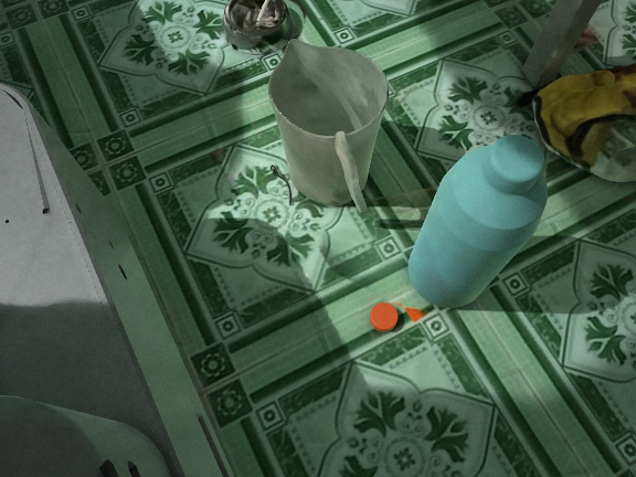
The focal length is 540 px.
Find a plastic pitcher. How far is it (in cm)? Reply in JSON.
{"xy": [326, 156], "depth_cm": 53.5}
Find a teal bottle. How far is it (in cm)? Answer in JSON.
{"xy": [495, 179], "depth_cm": 39.3}
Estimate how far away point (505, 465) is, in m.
0.534
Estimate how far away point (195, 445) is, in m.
0.371
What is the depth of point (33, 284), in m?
0.340
